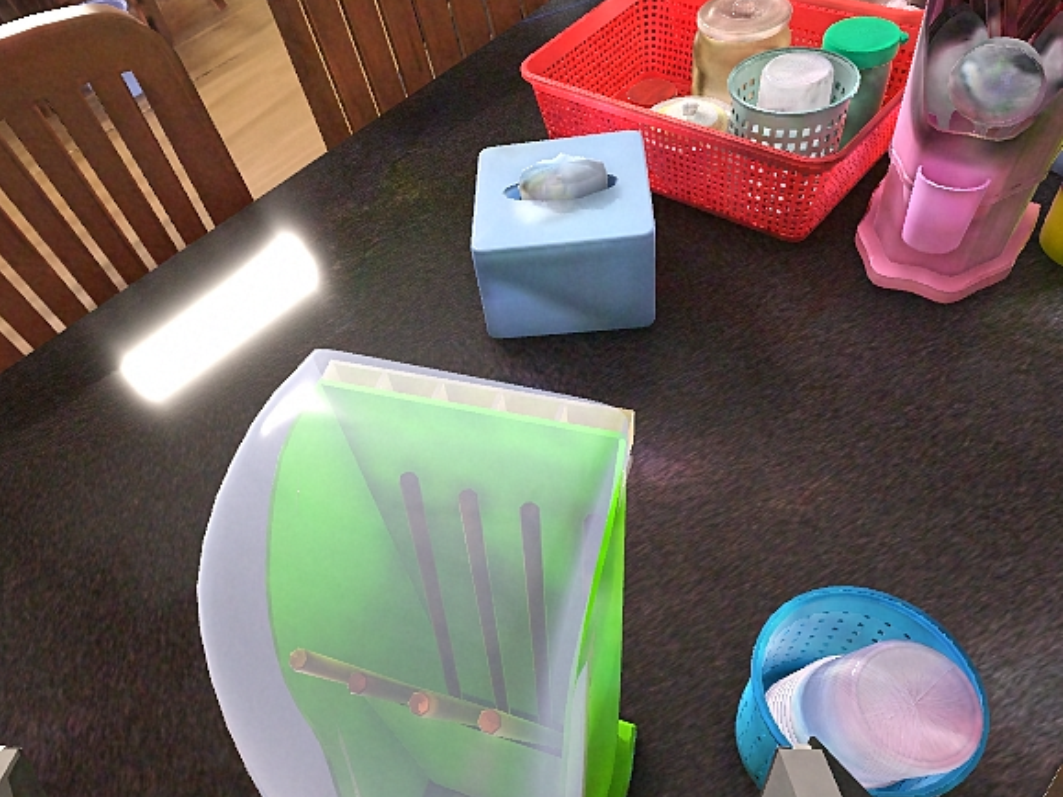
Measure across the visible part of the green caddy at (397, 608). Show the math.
True span ≈ 12.1 cm
Edges: (198, 608), (621, 608)
Span in pixels = 621 − 198 = 423 px
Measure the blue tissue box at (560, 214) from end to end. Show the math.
True span ≈ 15.9 cm
Edges: (551, 139), (574, 332)
Span in pixels = √((574 − 551)² + (332 − 139)²) = 194 px
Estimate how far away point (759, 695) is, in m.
0.33
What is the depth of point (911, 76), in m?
0.51
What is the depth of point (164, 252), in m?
0.87
